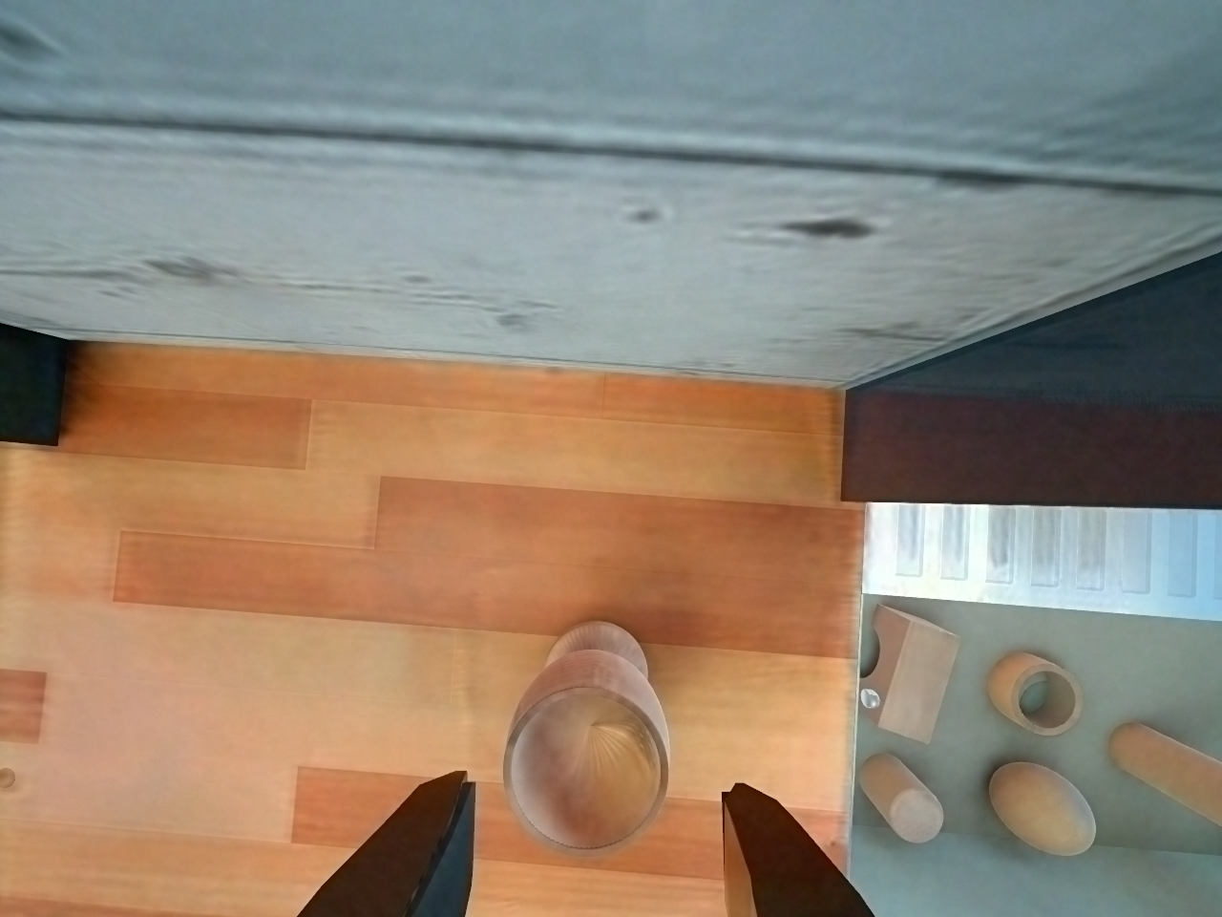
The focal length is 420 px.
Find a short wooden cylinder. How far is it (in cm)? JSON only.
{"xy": [892, 797], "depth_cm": 23.0}
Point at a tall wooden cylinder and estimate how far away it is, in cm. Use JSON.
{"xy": [1182, 770], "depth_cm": 22.3}
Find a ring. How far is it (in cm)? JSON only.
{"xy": [1019, 669], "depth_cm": 24.5}
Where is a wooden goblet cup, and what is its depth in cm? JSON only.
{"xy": [565, 779], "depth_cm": 12.8}
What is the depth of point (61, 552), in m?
0.175
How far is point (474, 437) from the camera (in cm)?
17.4
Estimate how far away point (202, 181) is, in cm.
6.7
